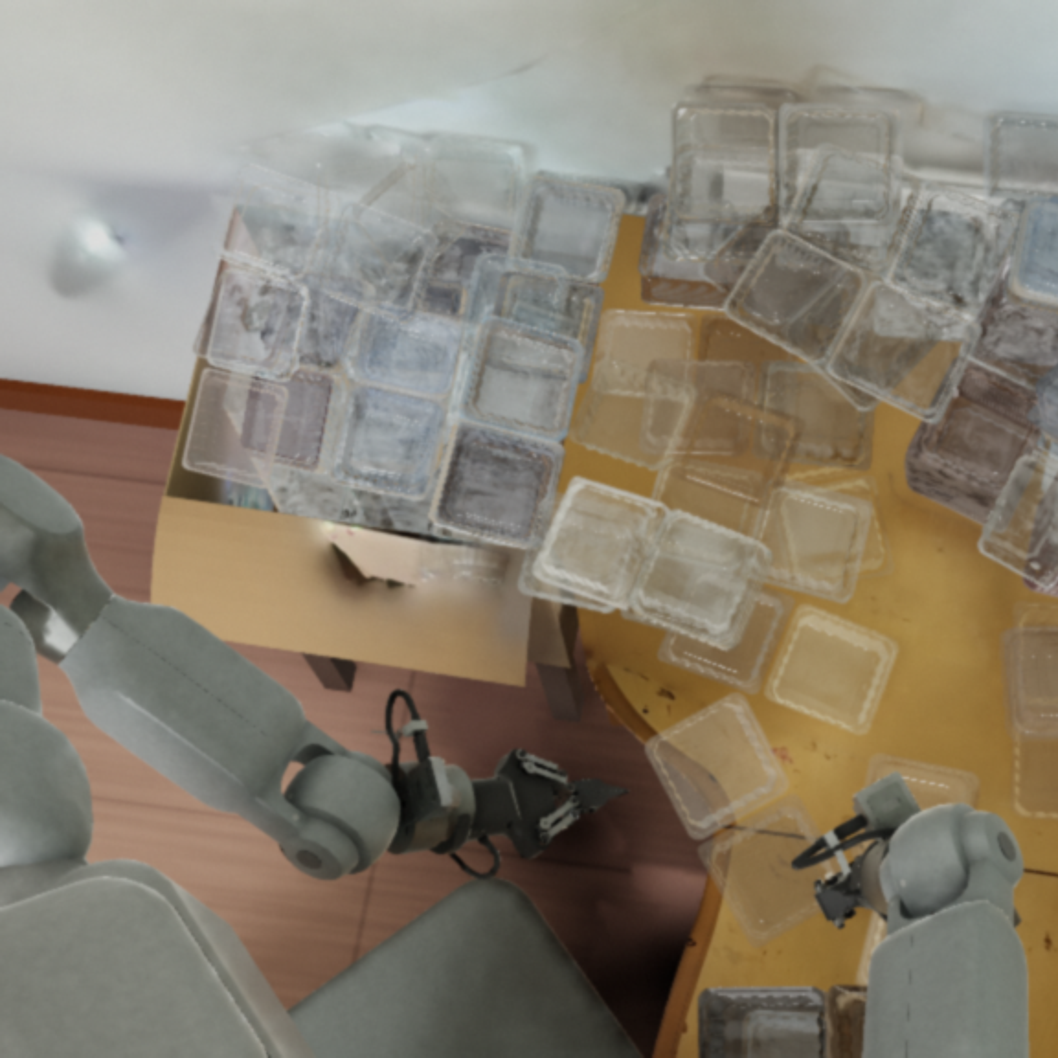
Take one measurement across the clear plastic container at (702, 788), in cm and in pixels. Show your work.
True size ~ 10.4 cm
Edges: (667, 793), (767, 739)
Apparent size = sqrt((767 - 667)**2 + (793 - 739)**2) = 114 px
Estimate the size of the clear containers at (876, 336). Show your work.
True size ~ 22.0 cm
Edges: (743, 272), (962, 378)
Apparent size = sqrt((962 - 743)**2 + (378 - 272)**2) = 243 px
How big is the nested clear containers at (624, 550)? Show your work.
True size ~ 20.7 cm
Edges: (552, 523), (758, 600)
Apparent size = sqrt((758 - 552)**2 + (600 - 523)**2) = 220 px
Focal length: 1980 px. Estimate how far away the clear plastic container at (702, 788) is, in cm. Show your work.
Distance from the camera = focal length * true size / apparent size = 1980 * 10.4 / 114 = 180.6 cm
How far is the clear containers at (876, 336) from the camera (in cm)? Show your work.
Distance from the camera = focal length * true size / apparent size = 1980 * 22.0 / 243 = 179.3 cm
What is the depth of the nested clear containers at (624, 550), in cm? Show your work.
Distance from the camera = focal length * true size / apparent size = 1980 * 20.7 / 220 = 186.3 cm
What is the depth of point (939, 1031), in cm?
129.0
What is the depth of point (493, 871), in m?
1.669
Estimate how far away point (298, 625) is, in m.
1.986
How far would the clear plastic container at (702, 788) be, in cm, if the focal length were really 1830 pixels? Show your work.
Distance from the camera = focal length * true size / apparent size = 1830 * 10.4 / 114 = 166.9 cm
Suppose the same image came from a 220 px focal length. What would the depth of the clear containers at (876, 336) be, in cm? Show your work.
Distance from the camera = focal length * true size / apparent size = 220 * 22.0 / 243 = 19.9 cm
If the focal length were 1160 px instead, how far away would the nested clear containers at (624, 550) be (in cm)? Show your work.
Distance from the camera = focal length * true size / apparent size = 1160 * 20.7 / 220 = 109.1 cm
